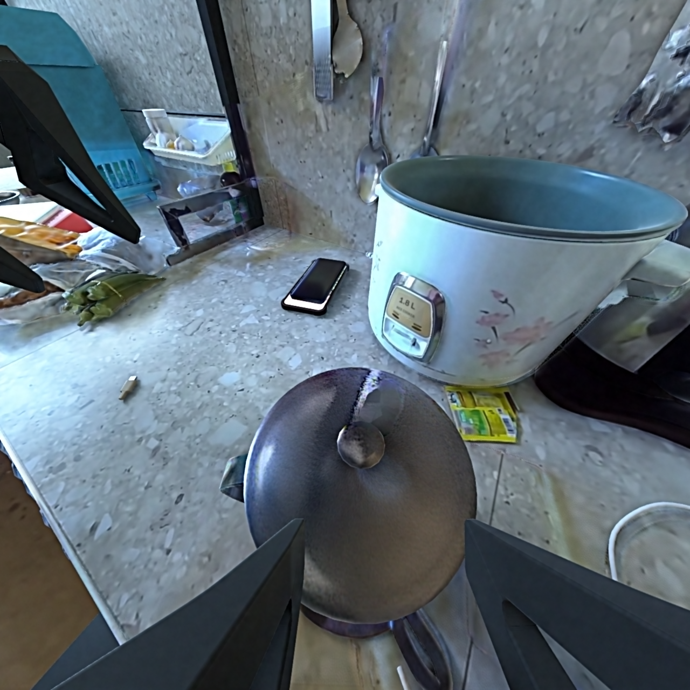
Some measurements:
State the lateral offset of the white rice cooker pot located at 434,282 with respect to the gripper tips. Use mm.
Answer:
Right by 70 mm.
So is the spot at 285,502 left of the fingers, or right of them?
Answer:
Left.
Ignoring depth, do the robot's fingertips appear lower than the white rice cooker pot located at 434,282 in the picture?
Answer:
Yes.
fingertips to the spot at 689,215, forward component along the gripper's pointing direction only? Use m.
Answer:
About 0.156 m.
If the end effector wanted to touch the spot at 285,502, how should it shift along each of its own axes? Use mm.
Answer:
Left by 38 mm, down by 22 mm, forward by 51 mm.
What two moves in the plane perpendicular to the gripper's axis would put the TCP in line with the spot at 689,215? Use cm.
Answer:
Right by 31.2 cm, up by 17.6 cm.
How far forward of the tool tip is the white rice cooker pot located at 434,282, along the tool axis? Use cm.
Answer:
About 14.8 cm.
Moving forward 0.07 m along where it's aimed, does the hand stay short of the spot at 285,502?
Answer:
No.
